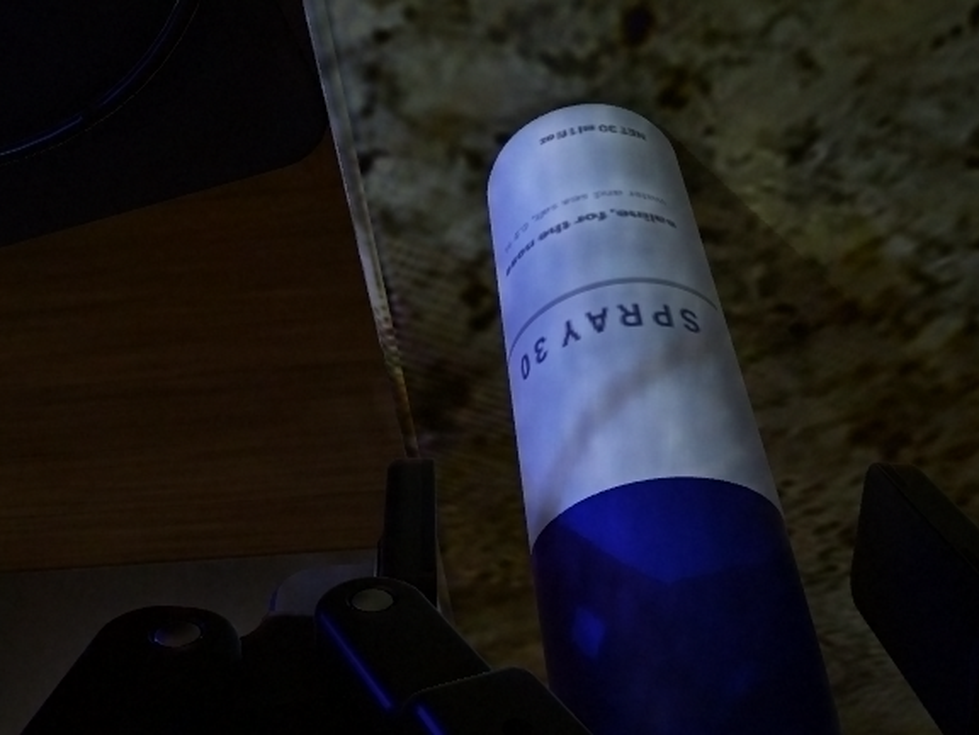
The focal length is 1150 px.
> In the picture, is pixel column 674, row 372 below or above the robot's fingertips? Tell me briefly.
In the picture, pixel column 674, row 372 is above the robot's fingertips.
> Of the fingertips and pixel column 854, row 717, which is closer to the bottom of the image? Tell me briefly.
Pixel column 854, row 717 is closer to the bottom edge than the fingertips.
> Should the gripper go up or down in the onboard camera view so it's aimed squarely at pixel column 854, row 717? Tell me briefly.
Move down in the image.
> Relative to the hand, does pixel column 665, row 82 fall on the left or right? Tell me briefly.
Confirmed: right.
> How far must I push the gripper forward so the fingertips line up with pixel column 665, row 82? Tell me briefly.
5.6 cm or so.
